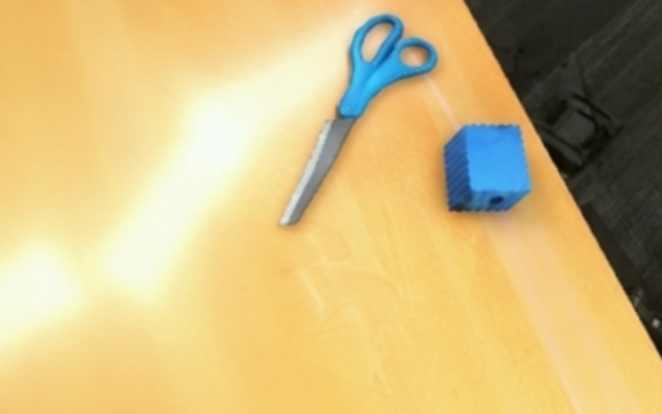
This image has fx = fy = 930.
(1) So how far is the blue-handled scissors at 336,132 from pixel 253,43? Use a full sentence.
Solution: distance from the blue-handled scissors at 336,132 to pixel 253,43 is roughly 0.122 m
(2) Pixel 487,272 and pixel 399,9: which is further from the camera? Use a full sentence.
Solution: Looking at pixel 487,272 and pixel 399,9, the one further back is pixel 399,9.
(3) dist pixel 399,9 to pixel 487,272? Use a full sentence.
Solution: From pixel 399,9 to pixel 487,272 it is 0.267 m.
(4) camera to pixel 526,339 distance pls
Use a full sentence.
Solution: Looking through the camera, pixel 526,339 is about 0.644 m away.
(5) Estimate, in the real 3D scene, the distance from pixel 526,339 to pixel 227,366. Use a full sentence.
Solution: The segment joining pixel 526,339 and pixel 227,366 has a length of 0.209 m.
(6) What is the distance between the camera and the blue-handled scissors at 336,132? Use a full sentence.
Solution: The blue-handled scissors at 336,132 is at a depth of 0.734 m.
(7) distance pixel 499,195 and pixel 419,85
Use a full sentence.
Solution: Measured in 3D, the distance from pixel 499,195 to pixel 419,85 is 0.138 m.
